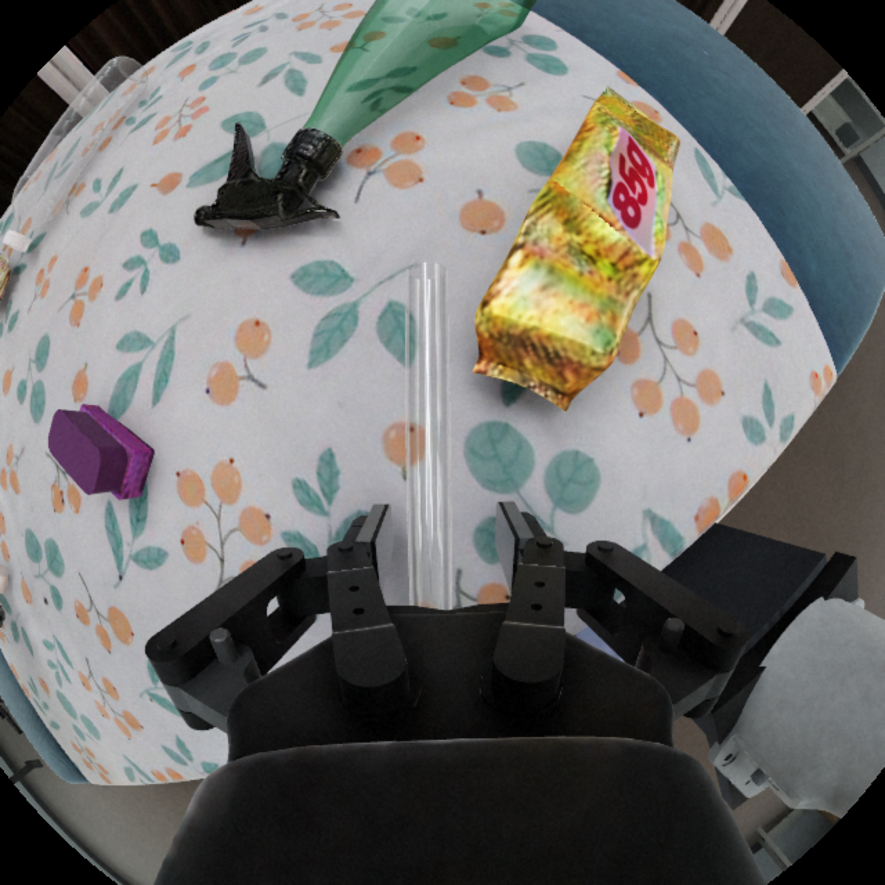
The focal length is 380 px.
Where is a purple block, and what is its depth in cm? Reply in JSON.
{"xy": [116, 466], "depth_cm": 14.8}
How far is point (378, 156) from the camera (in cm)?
17.7
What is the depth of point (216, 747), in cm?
17.5
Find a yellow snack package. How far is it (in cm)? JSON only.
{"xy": [595, 255], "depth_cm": 13.2}
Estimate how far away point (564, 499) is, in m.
0.177
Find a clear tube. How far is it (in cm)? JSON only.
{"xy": [429, 357], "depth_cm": 15.6}
